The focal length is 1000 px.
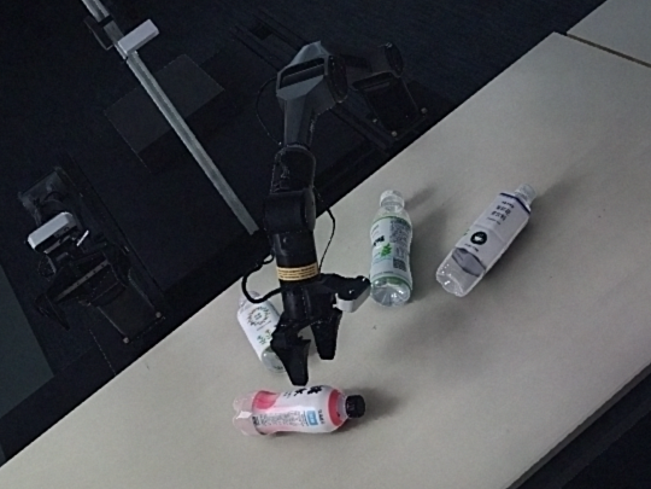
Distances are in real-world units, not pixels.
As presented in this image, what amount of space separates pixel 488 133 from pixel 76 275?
73.7 centimetres

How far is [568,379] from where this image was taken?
1.325 m

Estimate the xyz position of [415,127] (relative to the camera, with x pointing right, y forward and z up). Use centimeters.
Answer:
(16.9, 189.0, 22.0)

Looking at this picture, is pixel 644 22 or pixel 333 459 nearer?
pixel 333 459

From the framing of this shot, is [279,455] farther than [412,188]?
No

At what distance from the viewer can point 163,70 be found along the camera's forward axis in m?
2.345

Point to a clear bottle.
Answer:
(479, 256)

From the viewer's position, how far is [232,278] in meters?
1.901

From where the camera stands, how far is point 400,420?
1.406 m

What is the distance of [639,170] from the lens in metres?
1.532

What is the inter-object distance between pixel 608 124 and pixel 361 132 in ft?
1.660

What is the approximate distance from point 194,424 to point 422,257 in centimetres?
44.8

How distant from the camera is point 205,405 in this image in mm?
1605

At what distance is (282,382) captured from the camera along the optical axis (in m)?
1.563

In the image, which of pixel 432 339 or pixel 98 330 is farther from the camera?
pixel 98 330

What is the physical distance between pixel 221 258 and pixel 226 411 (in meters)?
0.420

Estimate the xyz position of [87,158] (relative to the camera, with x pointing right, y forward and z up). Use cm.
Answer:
(-55.2, 236.6, 19.8)

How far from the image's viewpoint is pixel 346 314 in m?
1.603
